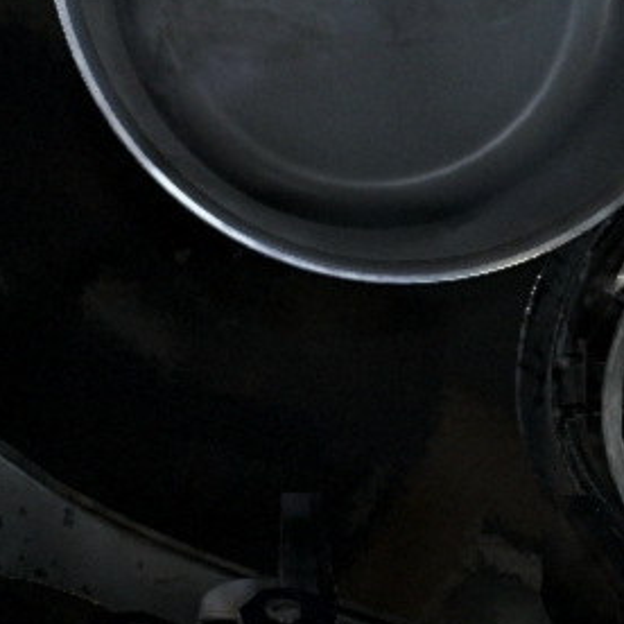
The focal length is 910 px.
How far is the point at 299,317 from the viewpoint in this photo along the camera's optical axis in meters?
0.35

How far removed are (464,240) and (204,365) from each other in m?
0.12

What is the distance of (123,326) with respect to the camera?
0.34 m

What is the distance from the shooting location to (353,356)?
0.35 meters

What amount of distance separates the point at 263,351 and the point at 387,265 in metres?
0.10

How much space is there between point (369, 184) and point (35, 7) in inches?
5.27

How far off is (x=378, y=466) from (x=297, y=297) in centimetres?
7.6

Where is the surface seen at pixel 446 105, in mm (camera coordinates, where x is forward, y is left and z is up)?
(329, -49, 76)

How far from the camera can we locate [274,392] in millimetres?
351

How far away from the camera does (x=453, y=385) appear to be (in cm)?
35.6

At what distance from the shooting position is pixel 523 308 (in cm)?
35.1

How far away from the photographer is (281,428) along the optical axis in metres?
0.35

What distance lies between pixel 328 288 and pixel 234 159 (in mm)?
61

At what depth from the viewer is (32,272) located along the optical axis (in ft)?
1.10

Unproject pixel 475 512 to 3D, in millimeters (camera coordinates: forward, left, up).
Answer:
(367, -66, -80)

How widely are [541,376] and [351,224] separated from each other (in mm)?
99

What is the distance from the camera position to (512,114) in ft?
1.09

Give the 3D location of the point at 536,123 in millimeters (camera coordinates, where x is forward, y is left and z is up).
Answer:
(331, -83, 70)
